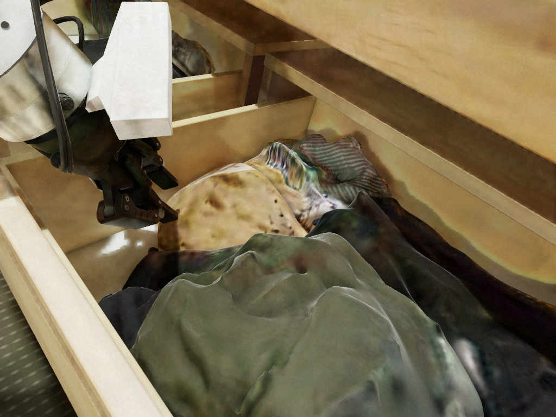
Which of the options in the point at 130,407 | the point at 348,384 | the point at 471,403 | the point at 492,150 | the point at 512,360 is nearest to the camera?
the point at 130,407

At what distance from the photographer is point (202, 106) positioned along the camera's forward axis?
24.83 inches

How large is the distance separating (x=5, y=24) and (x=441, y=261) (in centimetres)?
47.9

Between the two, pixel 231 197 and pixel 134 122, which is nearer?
pixel 134 122

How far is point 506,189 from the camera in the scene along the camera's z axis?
40.3 cm

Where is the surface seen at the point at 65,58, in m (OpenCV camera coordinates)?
(-0.146, -0.103, 0.254)

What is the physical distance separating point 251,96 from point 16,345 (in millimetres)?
821

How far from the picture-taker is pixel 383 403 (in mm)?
230

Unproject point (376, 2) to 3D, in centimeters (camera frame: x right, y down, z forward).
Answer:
(9.6, -20.1, 35.9)

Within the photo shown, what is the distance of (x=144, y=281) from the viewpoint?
0.410 meters

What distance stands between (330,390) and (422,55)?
300 mm

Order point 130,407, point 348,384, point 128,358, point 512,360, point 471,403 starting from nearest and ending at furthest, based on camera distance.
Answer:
point 130,407
point 348,384
point 128,358
point 471,403
point 512,360

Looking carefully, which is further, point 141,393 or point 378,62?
point 378,62

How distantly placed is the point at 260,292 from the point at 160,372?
0.095 metres

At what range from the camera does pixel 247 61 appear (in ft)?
2.016

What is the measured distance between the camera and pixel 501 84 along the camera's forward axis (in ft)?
1.012

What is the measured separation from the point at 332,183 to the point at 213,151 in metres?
0.182

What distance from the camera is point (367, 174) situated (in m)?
0.532

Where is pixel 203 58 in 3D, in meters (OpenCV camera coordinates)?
(-0.150, -0.303, 0.746)

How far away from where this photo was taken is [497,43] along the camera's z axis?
301 mm

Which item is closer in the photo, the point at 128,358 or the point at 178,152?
the point at 128,358

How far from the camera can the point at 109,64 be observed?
0.273 metres

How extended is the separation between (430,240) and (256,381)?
34.7 cm
